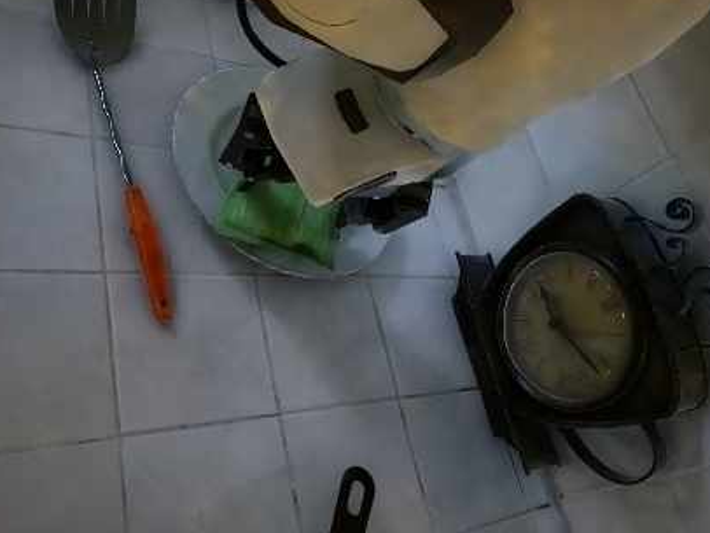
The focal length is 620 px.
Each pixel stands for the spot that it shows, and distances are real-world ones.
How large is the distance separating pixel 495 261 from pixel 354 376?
0.704 feet

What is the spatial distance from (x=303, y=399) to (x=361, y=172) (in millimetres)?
241

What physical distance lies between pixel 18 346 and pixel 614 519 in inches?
18.57

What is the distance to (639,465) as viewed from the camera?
0.497 meters

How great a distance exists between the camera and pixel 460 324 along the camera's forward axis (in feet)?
1.935

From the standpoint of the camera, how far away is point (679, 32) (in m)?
0.212

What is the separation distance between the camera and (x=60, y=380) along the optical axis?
38.5 centimetres

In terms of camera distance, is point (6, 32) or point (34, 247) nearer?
point (34, 247)

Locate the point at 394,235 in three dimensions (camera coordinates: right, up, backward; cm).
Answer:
(3.9, 3.1, -60.1)

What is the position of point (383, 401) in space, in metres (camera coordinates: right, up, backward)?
(0.024, -0.111, -0.509)

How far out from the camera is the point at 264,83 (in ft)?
0.911

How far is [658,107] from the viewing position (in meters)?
0.489

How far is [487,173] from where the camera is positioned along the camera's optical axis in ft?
2.103

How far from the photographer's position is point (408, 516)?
0.474m

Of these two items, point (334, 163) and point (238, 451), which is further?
point (238, 451)

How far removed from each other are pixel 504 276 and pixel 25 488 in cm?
40.1

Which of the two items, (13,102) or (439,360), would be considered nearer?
(13,102)
